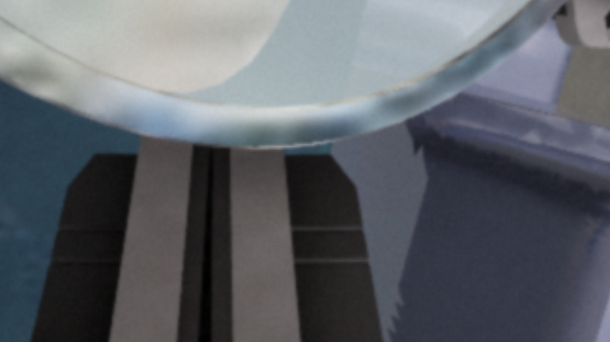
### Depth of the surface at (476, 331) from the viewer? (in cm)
48 cm from the camera.

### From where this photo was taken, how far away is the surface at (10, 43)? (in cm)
Roughly 6 cm.

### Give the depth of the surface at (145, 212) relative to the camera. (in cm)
8 cm or so.

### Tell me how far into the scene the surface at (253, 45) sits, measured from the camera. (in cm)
Somewhere near 7 cm.

